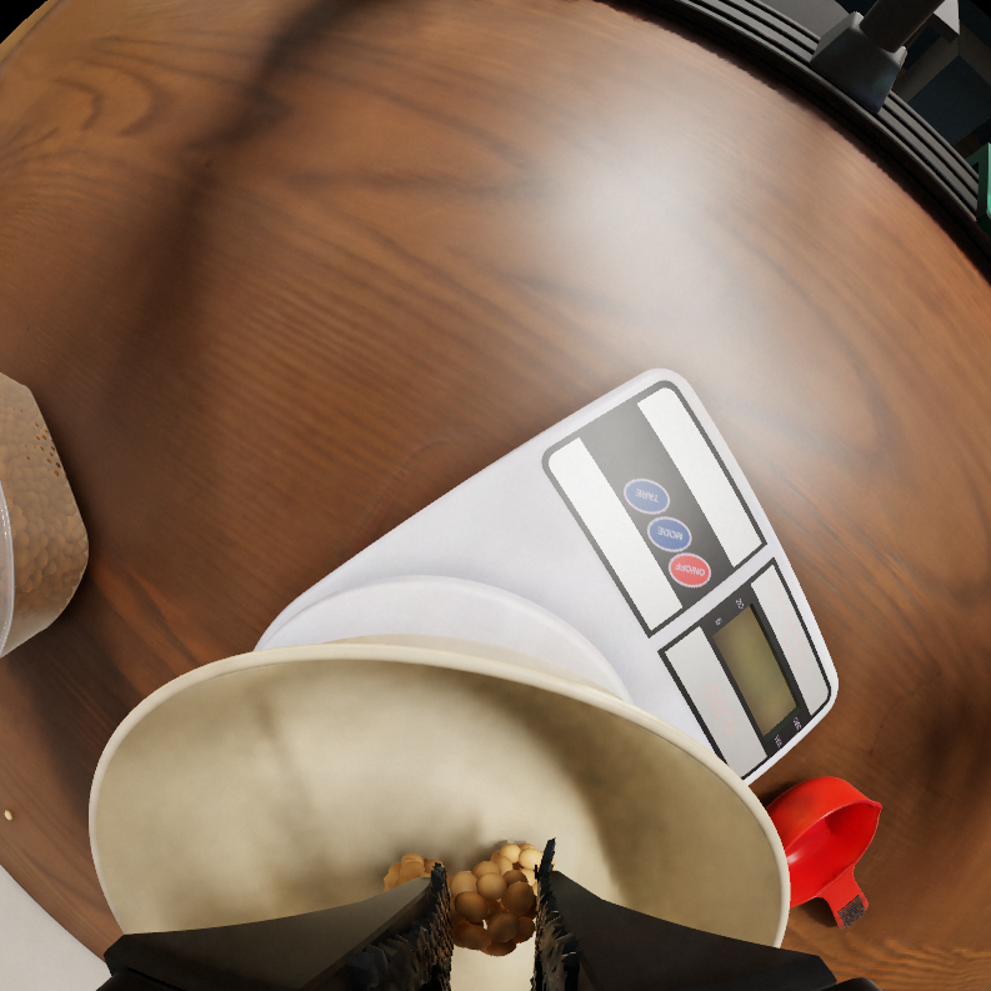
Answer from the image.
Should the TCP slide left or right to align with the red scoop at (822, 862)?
right
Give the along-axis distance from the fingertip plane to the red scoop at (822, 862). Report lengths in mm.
about 85 mm
